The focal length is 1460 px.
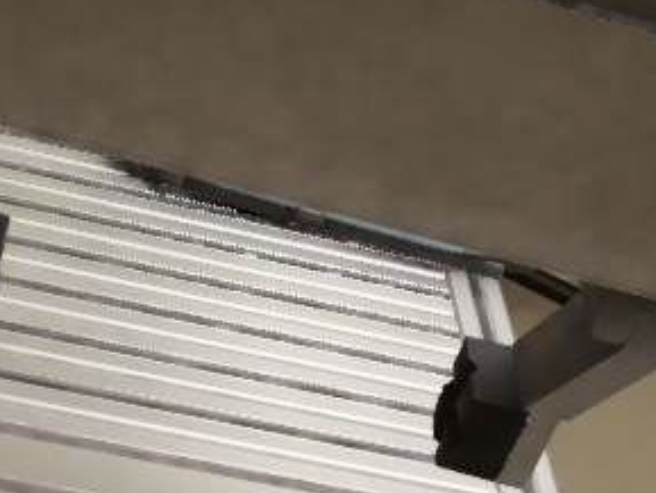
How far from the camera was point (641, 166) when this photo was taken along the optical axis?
7.87 inches

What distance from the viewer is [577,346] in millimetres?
234

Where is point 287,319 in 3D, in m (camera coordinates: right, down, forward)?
(-0.024, 0.042, 0.843)

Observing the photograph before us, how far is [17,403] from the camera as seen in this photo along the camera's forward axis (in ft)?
2.33

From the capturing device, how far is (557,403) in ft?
0.76

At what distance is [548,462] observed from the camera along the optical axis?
0.80 metres

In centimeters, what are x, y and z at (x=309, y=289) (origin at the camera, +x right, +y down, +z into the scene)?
(-1.1, 2.6, 87.2)

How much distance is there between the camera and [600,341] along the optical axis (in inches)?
9.08

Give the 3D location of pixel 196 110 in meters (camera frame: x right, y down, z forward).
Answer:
(-0.018, -0.018, 0.195)

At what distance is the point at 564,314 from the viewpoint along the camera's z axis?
0.24 metres

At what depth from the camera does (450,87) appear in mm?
194

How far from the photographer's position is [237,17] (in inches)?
7.44
